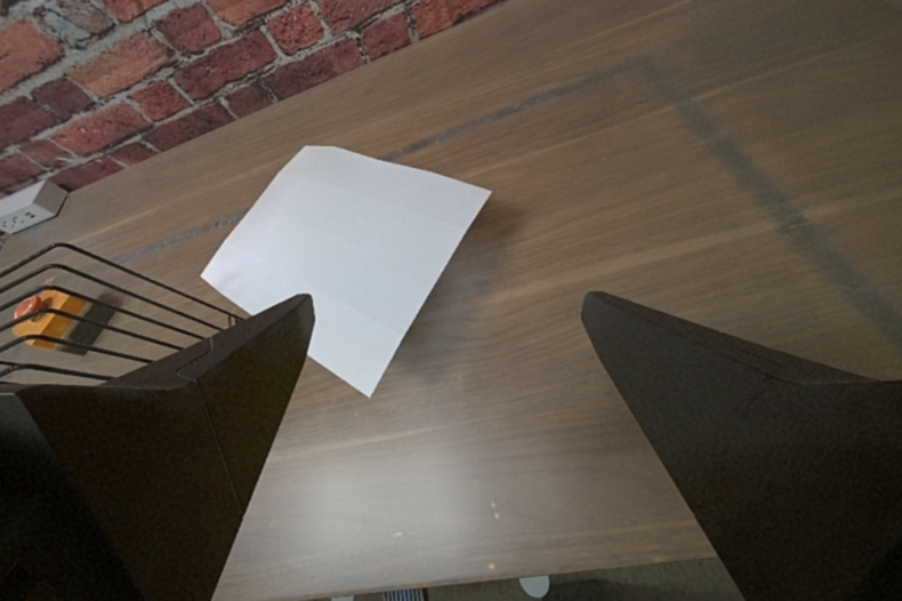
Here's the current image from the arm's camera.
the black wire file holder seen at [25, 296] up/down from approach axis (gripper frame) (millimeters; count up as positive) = -56
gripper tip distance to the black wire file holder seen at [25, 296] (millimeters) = 306
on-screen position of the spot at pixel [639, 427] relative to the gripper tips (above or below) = below
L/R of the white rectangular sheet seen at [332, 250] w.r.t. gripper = left
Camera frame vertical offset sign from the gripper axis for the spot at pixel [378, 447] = down
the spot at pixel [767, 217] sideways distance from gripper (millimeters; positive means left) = -312
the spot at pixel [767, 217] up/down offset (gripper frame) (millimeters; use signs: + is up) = -25
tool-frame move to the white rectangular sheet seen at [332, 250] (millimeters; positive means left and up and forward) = 89, -62, 220
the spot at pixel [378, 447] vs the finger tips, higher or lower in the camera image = lower
